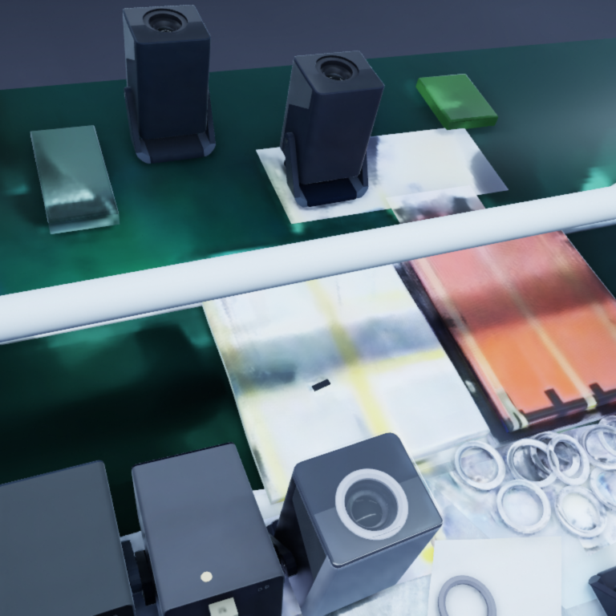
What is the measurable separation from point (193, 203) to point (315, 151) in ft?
0.887

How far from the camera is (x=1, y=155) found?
1.412 meters

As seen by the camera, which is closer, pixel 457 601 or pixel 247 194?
pixel 457 601

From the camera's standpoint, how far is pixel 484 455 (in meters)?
1.165

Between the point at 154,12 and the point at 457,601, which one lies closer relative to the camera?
the point at 457,601

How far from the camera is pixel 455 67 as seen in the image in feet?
6.155

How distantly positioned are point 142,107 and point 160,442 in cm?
68.4

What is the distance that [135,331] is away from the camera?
3.969ft

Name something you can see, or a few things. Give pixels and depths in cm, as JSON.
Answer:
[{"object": "ring", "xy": [500, 462], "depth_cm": 114.3}, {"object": "dark grey upright box", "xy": [173, 122], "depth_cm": 143.5}, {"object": "black housing", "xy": [340, 535], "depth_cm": 76.8}]

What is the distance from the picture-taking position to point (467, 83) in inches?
70.28

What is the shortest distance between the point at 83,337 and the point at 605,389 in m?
0.922

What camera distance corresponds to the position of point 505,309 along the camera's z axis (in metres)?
1.326

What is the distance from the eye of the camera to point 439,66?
1.865 metres

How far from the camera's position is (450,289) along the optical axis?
133.9 centimetres

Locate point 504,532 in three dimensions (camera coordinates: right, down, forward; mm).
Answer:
(307, 353, 1085)

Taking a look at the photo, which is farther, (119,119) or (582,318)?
(119,119)

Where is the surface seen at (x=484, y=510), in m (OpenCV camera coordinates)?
(0.282, 0.323, 1.103)

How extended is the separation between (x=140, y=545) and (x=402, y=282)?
67.7 cm
